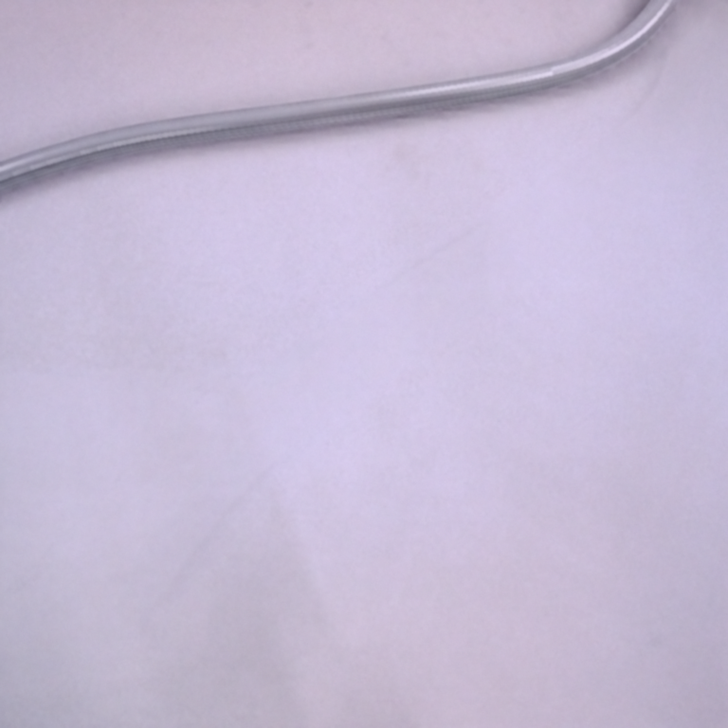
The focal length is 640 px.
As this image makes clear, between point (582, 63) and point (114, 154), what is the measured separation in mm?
140

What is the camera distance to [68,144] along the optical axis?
0.177m

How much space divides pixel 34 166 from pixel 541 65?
0.489 feet

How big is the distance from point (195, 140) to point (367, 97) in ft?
0.167

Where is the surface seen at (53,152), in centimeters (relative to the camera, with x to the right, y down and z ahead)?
(-8.6, -5.9, 17.6)

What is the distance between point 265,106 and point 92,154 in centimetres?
5.0

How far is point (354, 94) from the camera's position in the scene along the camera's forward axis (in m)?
0.187

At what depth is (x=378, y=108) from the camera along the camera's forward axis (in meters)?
0.186

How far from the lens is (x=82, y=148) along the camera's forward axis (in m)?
0.177

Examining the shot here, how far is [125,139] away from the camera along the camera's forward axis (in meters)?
0.179

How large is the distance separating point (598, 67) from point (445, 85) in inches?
1.87

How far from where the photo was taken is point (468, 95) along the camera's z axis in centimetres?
18.9

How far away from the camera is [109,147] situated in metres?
0.179

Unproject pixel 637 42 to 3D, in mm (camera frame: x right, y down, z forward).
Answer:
(82, -96, 191)

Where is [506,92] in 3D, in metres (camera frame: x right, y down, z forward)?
(0.043, -0.081, 0.191)

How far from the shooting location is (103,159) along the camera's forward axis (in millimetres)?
182

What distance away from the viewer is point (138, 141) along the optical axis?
0.589 ft
